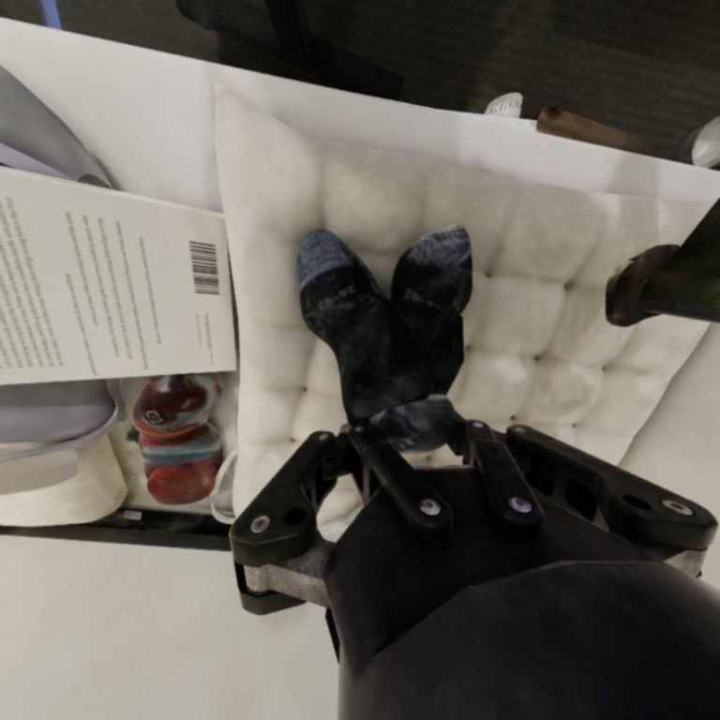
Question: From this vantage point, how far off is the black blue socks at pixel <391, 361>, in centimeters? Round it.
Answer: 12 centimeters

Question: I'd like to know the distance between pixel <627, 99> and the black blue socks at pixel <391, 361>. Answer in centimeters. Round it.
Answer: 138 centimeters

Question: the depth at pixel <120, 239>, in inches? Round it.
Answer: 6 inches

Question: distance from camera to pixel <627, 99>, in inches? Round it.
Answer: 29 inches

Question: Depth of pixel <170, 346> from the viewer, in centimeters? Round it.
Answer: 19 centimeters

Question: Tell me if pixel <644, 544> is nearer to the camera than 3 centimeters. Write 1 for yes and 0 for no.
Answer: 0

